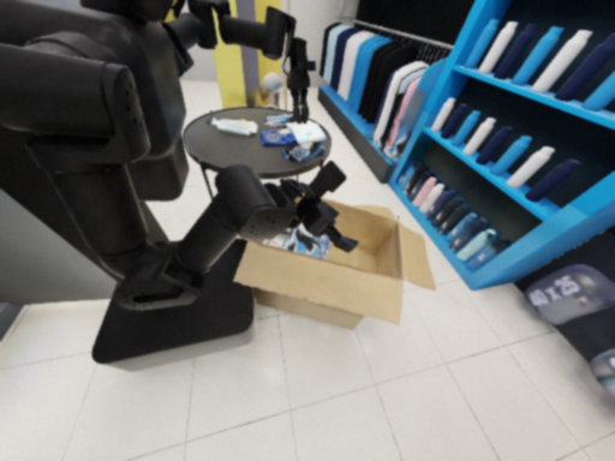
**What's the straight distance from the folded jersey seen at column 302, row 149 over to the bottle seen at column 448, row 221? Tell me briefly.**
Looks like 1365mm.

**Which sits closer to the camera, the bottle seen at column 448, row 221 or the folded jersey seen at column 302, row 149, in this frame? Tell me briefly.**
Looks like the folded jersey.

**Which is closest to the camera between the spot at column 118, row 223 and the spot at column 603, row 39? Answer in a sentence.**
The spot at column 118, row 223 is closer to the camera.

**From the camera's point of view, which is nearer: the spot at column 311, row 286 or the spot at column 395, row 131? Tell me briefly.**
Should be the spot at column 311, row 286.

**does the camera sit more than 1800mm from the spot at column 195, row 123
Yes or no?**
no

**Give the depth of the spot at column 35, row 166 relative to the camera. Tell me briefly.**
About 436mm from the camera.

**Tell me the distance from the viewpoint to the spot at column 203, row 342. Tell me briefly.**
870mm.

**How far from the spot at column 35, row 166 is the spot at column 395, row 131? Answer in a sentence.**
It comes to 2213mm.

